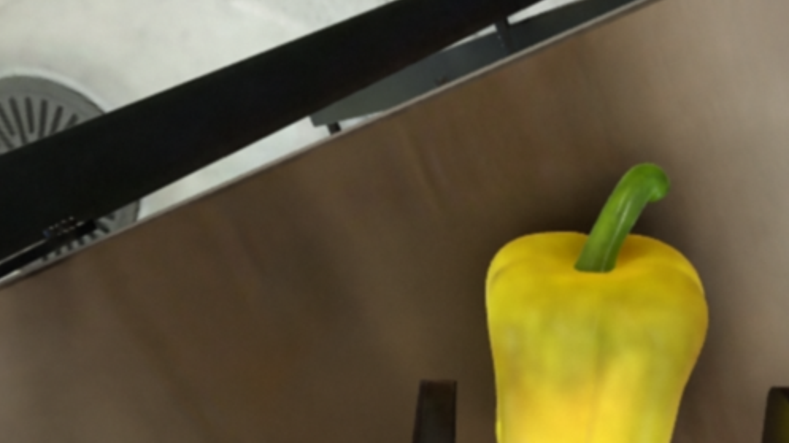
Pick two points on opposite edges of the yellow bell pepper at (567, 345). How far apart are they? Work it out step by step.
Real size ≈ 4.1 cm
Opposite edges: (492, 352), (706, 334)
Apparent size = √((706 - 492)² + (352 - 334)²) = 215 px
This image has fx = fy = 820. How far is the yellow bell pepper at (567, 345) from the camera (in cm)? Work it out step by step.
Distance from the camera = focal length · real size / apparent size = 820 · 4.1 / 215 = 15.6 cm
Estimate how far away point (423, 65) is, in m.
0.58
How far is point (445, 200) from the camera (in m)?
0.19
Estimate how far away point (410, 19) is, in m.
0.39
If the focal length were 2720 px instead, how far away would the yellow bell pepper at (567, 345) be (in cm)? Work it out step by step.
Distance from the camera = focal length · real size / apparent size = 2720 · 4.1 / 215 = 51.9 cm
